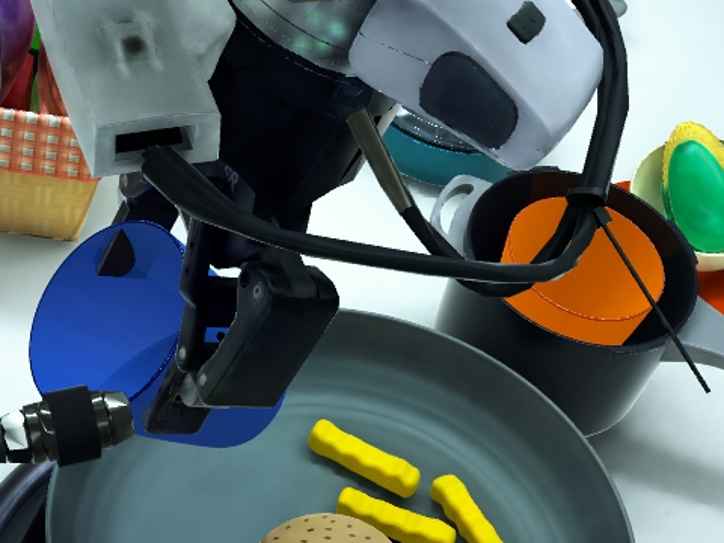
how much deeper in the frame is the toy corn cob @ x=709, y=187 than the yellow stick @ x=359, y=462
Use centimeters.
Roughly 16.5 cm.
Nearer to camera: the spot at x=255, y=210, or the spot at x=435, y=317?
The spot at x=255, y=210.
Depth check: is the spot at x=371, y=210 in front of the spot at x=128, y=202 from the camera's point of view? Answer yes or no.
No.
